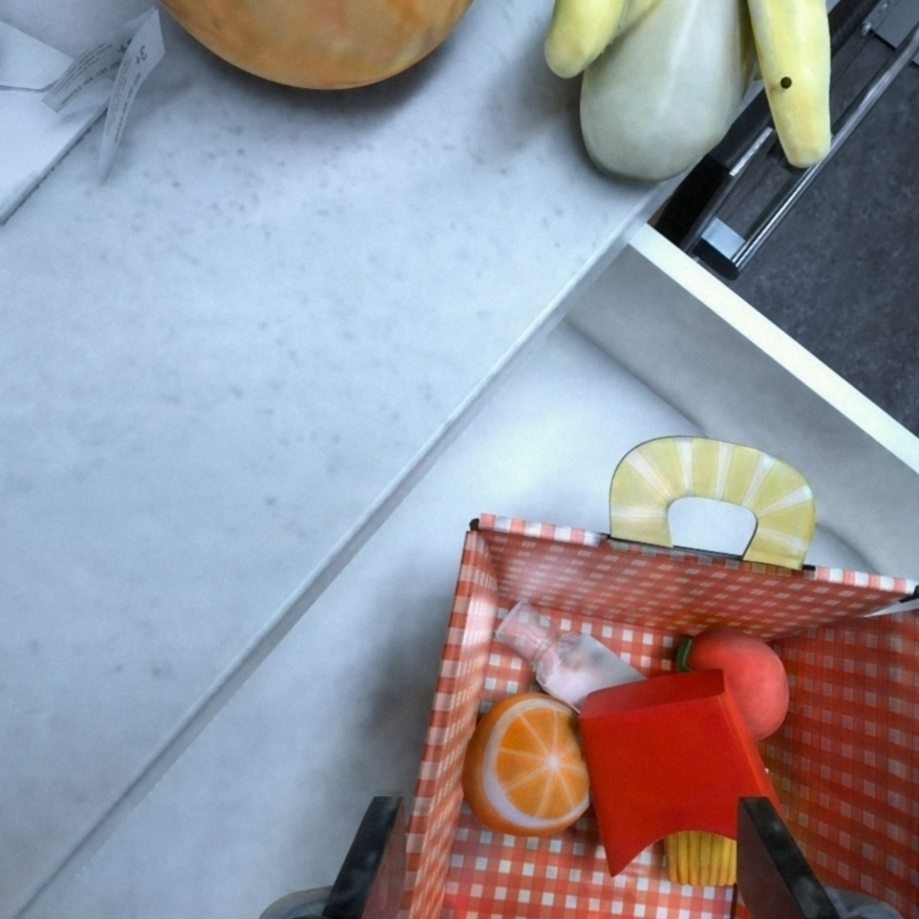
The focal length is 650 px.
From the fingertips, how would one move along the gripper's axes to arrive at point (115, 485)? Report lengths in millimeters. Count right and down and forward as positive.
-109, -78, 8
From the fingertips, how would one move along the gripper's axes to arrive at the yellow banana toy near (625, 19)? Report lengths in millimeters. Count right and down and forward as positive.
15, -197, 26
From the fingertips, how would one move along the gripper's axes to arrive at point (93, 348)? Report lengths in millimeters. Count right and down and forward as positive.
-119, -111, 16
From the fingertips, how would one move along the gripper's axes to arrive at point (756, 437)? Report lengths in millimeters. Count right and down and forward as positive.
103, -83, 179
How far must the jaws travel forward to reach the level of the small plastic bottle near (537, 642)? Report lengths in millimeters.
135
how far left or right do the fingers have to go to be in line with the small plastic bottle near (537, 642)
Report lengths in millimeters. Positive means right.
-7
